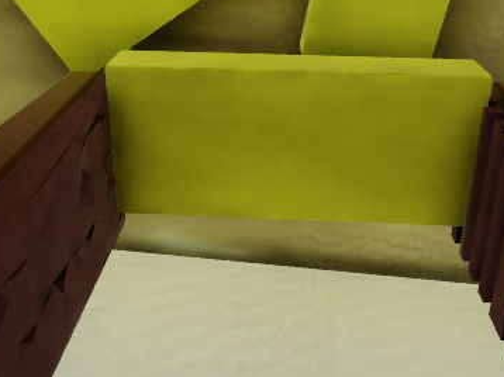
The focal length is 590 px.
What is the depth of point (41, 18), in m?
0.093
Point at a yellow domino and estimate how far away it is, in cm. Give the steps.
Position in the image: (262, 121)
Endpoints: (111, 133), (476, 143)
Apparent size = √((476 - 111)² + (143 - 133)²) = 365 px
True size ≈ 4.4 cm
Distance from the camera = focal length · true size / apparent size = 590 · 4.4 / 365 = 7.1 cm
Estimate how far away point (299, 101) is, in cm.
7.0
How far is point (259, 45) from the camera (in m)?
0.101
